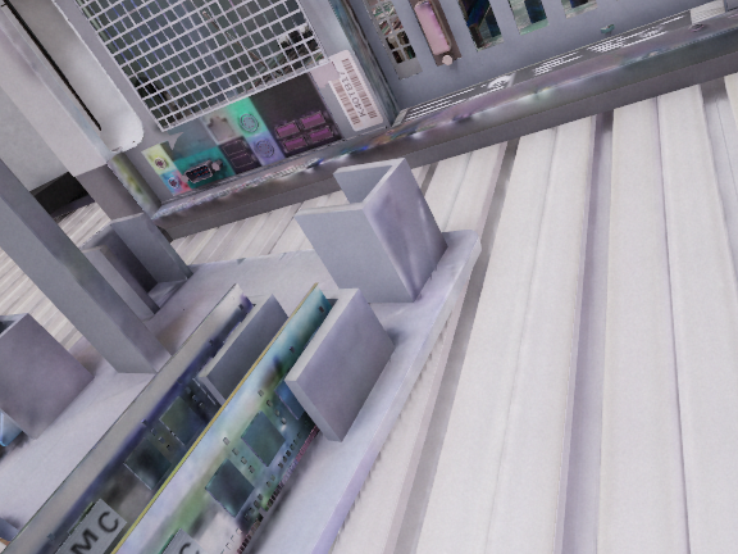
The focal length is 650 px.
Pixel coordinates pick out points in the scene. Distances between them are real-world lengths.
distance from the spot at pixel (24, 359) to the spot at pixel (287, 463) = 0.146 metres
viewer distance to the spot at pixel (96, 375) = 0.279 metres
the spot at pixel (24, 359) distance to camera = 0.257 metres
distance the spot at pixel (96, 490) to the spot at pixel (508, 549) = 0.102 metres
